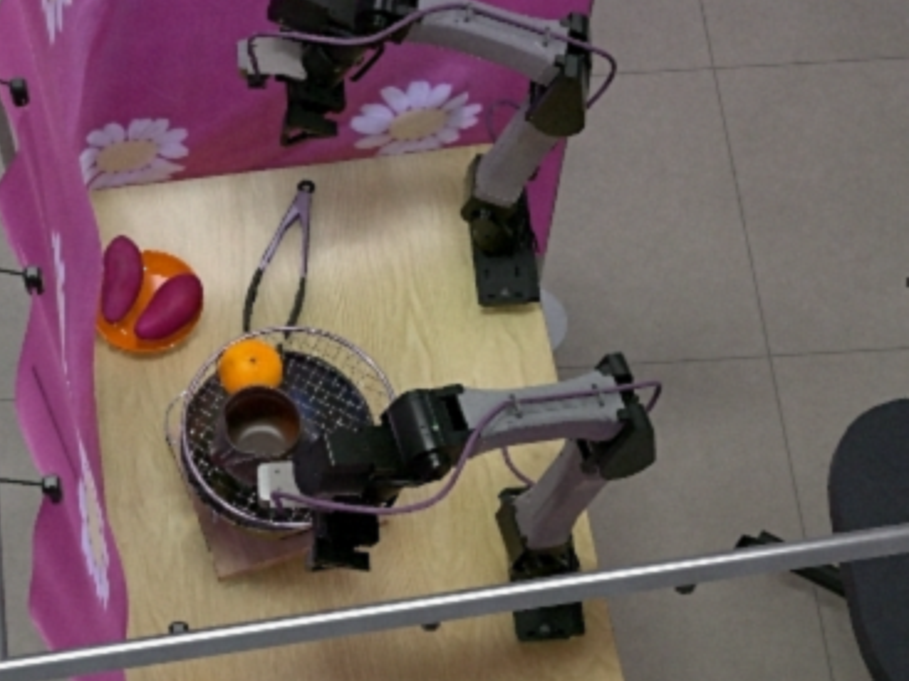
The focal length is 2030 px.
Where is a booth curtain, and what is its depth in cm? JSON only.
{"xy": [65, 333], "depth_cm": 212.9}
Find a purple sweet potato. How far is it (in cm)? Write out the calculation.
Position in the image: (177, 310)
Edge pixels: (140, 339), (199, 279)
Size in pixels = sqrt((199 - 140)^2 + (339 - 279)^2) = 84 px
Actual size: about 11.3 cm
Distance = focal length * actual size / size in pixels = 2030 * 11.3 / 84 = 273.1 cm
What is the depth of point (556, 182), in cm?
297.4
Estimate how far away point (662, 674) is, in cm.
321.3
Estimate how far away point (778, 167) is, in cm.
367.0
